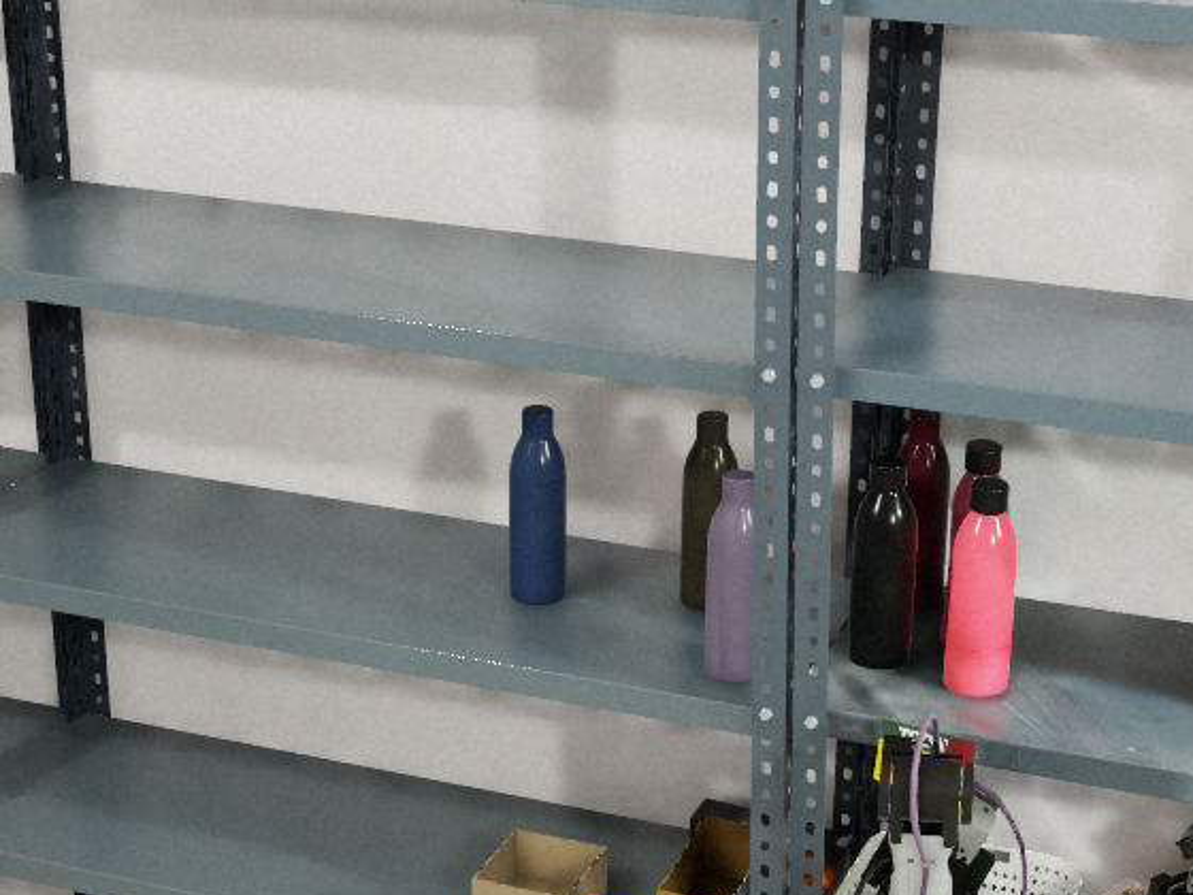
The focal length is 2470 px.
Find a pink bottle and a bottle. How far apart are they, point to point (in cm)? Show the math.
Pink bottle: pixel (978, 631), depth ≈ 260.5 cm
Bottle: pixel (540, 486), depth ≈ 280.7 cm
Difference in the image plane ≈ 49.9 cm
Depth difference = 280.7 - 260.5 = 20.2 cm
Distance = √(difference in the image plane² + depth difference²) = √(49.9² + 20.2²) = 53.8 cm
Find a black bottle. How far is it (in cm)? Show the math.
Pixel: (878, 572)
Opposite edges: (878, 668), (889, 456)
Span in pixels = √((889 - 878)² + (668 - 456)²) = 212 px
True span ≈ 23.6 cm
Distance = focal length × true span / span in pixels = 2470 × 23.6 / 212 = 275.0 cm
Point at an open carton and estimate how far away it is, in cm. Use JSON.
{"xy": [516, 883], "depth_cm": 301.4}
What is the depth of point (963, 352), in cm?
250.4
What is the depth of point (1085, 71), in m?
2.661
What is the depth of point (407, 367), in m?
3.076
